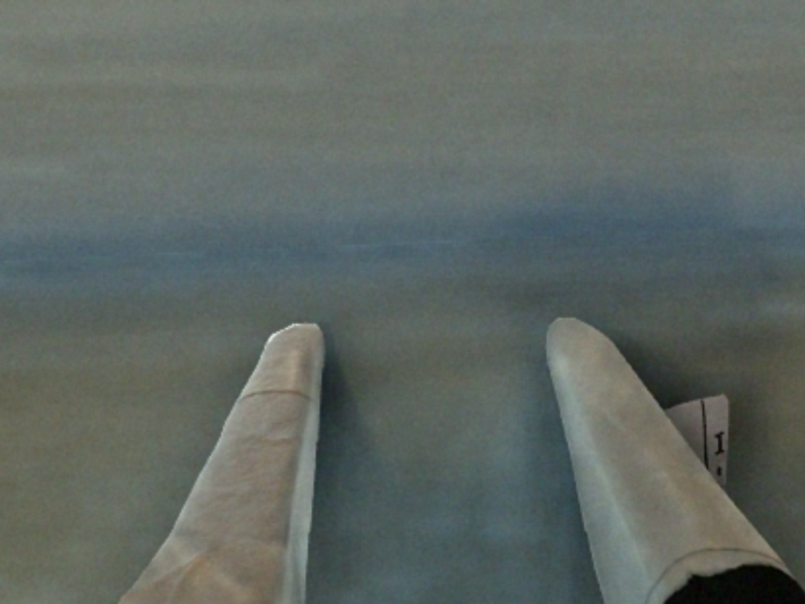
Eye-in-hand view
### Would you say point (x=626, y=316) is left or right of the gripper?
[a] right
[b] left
a

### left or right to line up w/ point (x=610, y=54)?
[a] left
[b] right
b

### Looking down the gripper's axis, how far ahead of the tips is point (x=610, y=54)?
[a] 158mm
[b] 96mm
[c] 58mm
b

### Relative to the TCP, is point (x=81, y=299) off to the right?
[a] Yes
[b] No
b

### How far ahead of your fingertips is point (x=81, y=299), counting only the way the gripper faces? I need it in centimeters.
1.8cm.

